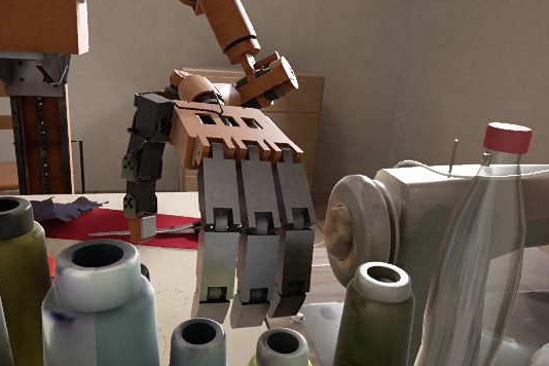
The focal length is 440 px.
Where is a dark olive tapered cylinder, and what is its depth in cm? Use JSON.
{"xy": [389, 321], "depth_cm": 34.8}
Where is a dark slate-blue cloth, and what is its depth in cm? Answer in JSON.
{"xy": [43, 207], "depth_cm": 71.7}
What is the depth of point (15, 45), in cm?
93.2
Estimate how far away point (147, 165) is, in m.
0.509
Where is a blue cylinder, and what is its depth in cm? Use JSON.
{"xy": [194, 362], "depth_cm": 25.9}
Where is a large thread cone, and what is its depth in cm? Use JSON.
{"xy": [85, 357], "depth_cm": 23.5}
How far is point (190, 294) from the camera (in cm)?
56.4
